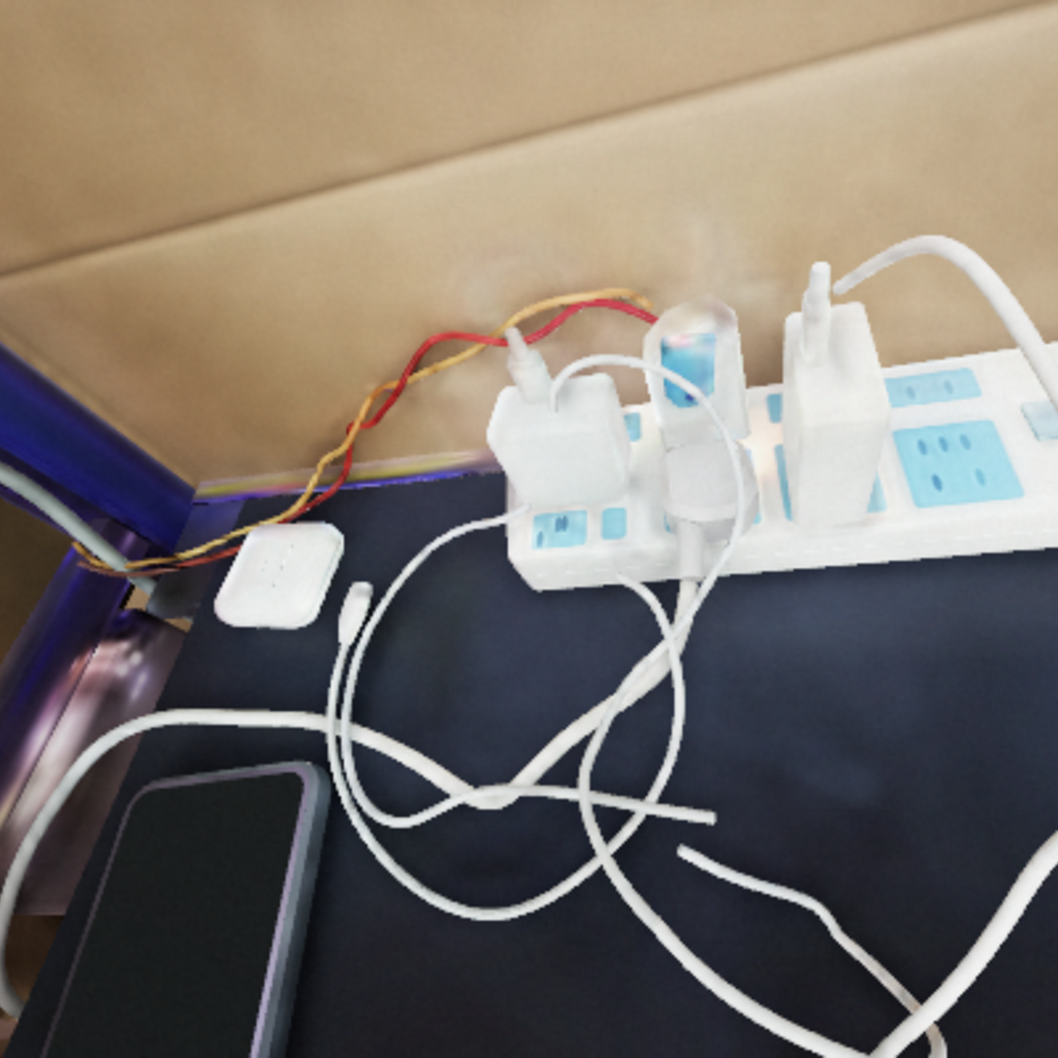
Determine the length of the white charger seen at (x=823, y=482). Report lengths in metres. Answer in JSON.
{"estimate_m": 0.066}
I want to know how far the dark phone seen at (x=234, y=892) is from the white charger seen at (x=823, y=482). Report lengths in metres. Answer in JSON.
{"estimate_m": 0.227}
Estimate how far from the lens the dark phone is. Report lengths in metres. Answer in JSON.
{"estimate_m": 0.196}
